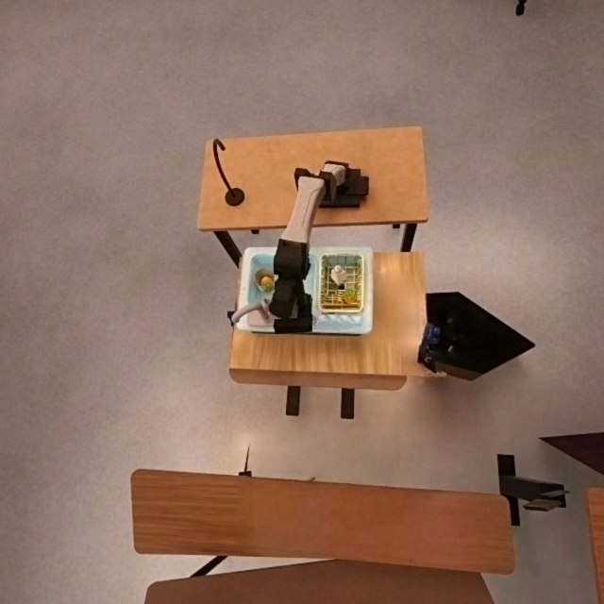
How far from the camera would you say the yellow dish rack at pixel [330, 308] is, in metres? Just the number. 1.3
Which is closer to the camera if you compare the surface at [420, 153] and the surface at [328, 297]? surface at [328, 297]
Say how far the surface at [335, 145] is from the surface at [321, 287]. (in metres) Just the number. 0.6
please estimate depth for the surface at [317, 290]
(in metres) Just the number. 1.3
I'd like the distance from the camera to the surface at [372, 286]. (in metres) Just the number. 1.3
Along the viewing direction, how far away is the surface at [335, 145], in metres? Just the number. 1.6
